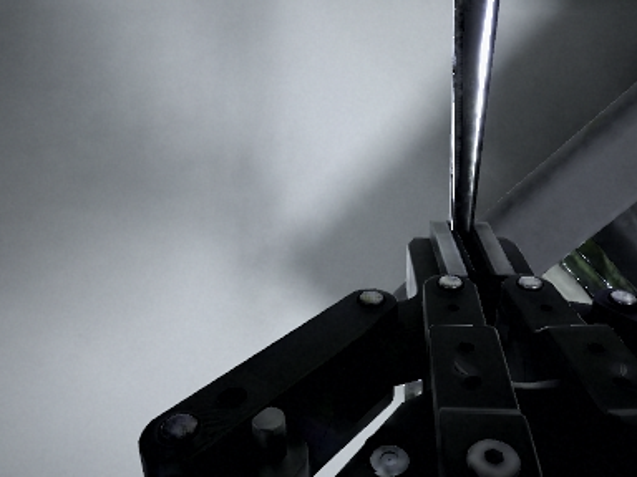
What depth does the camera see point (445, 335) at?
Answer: 9.4 centimetres
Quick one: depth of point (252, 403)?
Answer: 8.7 centimetres
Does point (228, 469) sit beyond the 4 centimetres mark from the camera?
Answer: yes
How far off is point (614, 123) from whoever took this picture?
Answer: 19.5 centimetres
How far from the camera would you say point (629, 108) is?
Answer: 19.3 centimetres
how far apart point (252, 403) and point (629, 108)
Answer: 17.9 centimetres
